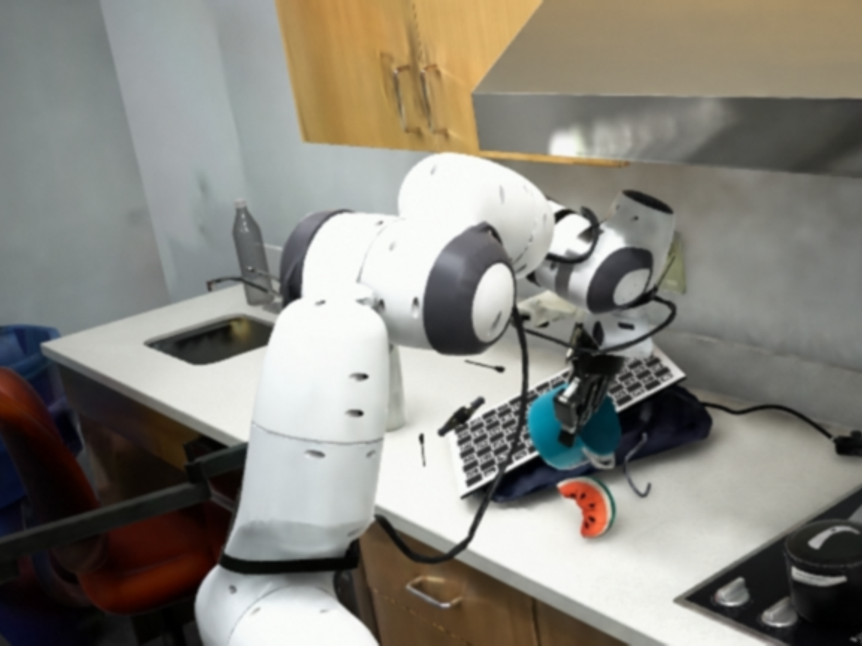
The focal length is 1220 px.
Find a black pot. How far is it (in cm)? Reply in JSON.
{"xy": [831, 588], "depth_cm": 138.1}
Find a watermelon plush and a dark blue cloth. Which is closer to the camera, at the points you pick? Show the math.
Watermelon plush: pixel (597, 513), depth ~ 169.5 cm
Dark blue cloth: pixel (638, 435), depth ~ 188.2 cm
Comparison: 169.5 < 188.2
Closer to the camera: watermelon plush
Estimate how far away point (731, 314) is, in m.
2.086
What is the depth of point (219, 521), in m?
2.427
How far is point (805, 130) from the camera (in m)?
1.105
